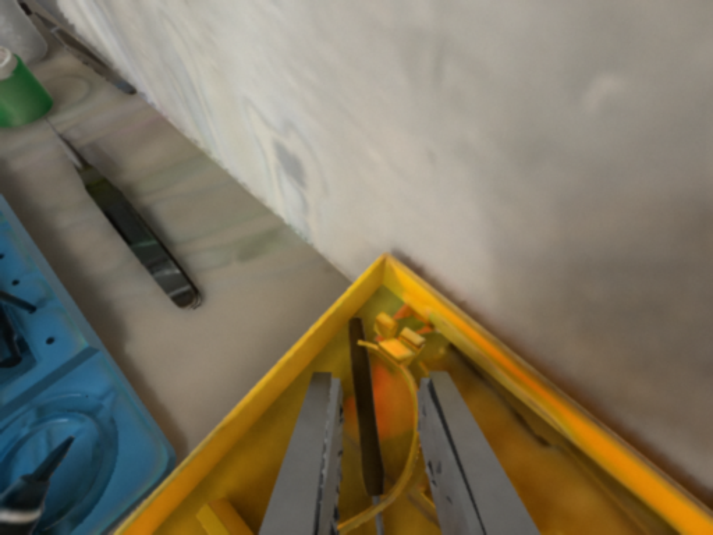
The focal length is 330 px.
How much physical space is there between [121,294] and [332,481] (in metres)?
0.12

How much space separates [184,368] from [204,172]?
0.315ft

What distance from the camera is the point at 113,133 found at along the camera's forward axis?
17.3cm

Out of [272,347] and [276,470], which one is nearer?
[276,470]

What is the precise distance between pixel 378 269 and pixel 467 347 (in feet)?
0.11

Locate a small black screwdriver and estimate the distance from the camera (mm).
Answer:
(366, 435), 78 mm

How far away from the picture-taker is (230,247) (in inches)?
5.50

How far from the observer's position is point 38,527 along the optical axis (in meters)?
0.09

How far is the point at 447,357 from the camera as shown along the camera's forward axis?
9.2cm

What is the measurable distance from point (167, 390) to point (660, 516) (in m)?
0.14

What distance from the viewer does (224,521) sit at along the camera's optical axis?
0.217ft

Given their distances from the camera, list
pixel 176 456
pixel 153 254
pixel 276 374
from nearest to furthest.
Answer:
1. pixel 276 374
2. pixel 176 456
3. pixel 153 254

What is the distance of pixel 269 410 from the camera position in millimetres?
85

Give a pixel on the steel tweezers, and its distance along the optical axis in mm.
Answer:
[78,46], 198 mm

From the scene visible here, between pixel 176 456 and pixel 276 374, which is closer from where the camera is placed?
pixel 276 374

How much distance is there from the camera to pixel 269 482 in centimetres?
7.7

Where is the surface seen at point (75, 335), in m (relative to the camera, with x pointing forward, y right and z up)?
(0.108, -0.093, -0.022)

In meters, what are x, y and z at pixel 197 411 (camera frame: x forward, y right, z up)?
(0.108, -0.053, -0.048)

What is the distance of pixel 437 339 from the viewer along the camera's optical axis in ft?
0.31
